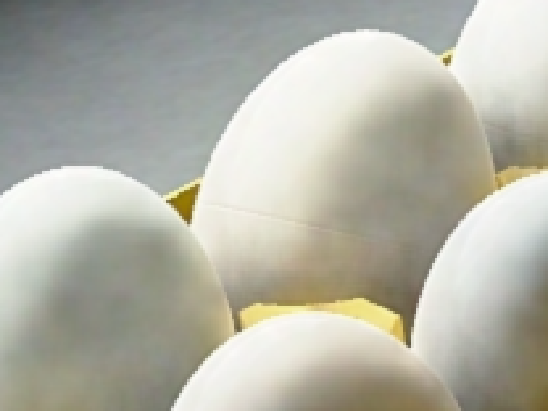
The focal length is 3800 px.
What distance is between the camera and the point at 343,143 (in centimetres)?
47.8

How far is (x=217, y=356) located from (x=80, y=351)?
2.9 centimetres

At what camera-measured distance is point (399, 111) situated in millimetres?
480

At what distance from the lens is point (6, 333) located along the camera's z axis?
0.454 metres

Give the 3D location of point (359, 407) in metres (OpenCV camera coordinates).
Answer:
(0.009, 0.022, 0.419)

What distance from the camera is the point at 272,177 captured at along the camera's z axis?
1.571 feet

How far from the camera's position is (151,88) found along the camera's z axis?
0.616m

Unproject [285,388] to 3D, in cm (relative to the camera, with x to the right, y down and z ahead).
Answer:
(0.1, 2.0, 41.9)

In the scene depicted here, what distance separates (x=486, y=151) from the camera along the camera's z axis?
490 millimetres

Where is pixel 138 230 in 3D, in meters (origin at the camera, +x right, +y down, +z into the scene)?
(-0.016, 0.003, 0.458)

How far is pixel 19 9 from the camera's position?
653mm

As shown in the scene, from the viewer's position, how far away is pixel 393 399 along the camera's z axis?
0.422 meters

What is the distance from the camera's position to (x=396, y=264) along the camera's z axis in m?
0.476
